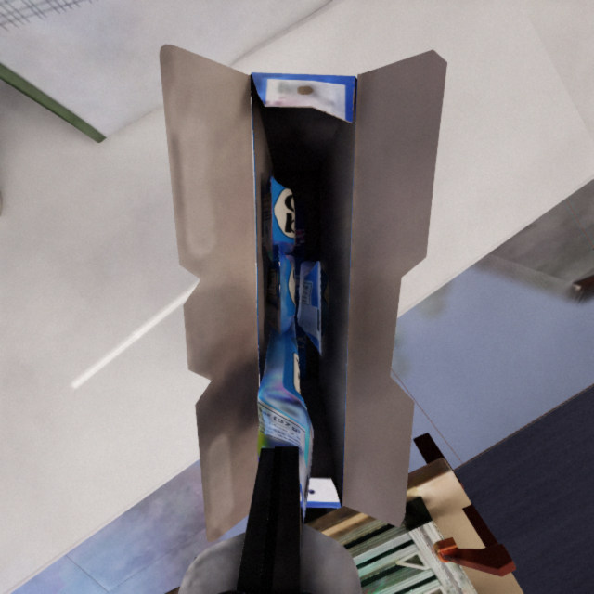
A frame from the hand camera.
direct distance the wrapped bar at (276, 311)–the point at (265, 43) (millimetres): 226
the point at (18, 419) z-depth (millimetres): 290
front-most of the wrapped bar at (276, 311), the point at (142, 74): wrapped bar at (276, 311)
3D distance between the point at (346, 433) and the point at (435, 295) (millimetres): 1147
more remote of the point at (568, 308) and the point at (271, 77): point at (568, 308)
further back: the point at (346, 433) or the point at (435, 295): point at (435, 295)
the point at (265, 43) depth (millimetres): 226
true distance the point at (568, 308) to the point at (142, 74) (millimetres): 1573
